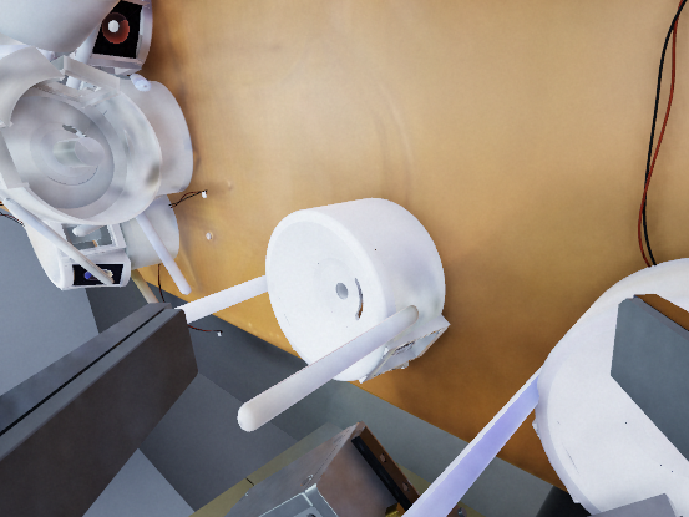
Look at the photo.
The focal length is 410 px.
How far do the arm's fingertips sit from the white plastic housing at (x=379, y=254)? Roughly is fine. approximately 12 cm
